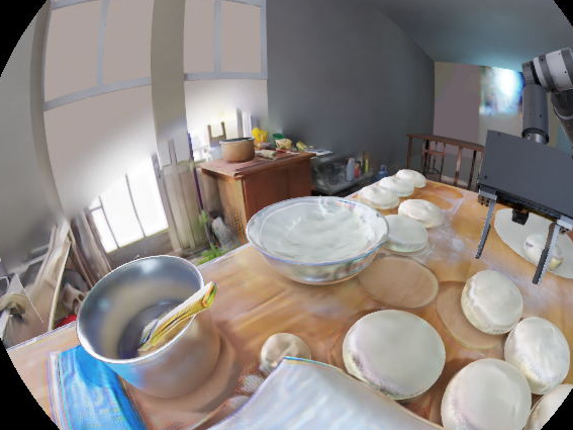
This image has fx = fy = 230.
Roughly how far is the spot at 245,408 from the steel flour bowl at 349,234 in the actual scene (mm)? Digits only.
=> 280
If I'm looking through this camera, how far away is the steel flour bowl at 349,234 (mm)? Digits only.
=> 343
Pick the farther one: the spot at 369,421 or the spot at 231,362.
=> spot at 231,362
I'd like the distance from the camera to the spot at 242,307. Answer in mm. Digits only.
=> 259
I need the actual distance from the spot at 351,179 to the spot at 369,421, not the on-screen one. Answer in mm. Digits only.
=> 2060
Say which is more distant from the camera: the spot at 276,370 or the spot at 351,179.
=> spot at 351,179
